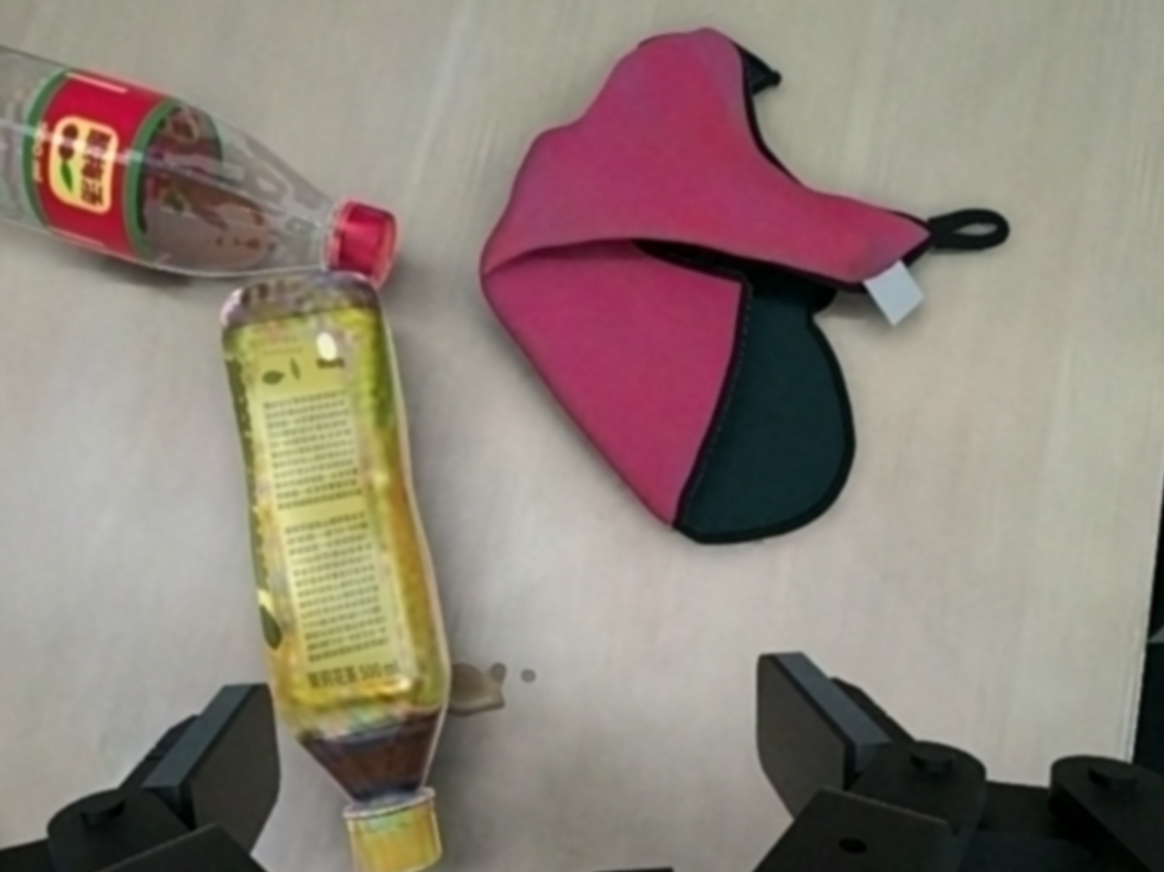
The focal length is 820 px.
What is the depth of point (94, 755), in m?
0.318
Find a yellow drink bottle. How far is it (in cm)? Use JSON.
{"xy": [325, 537], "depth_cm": 27.5}
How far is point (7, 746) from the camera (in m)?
0.318
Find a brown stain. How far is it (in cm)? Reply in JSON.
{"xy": [487, 698], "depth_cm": 32.3}
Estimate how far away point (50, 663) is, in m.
0.323
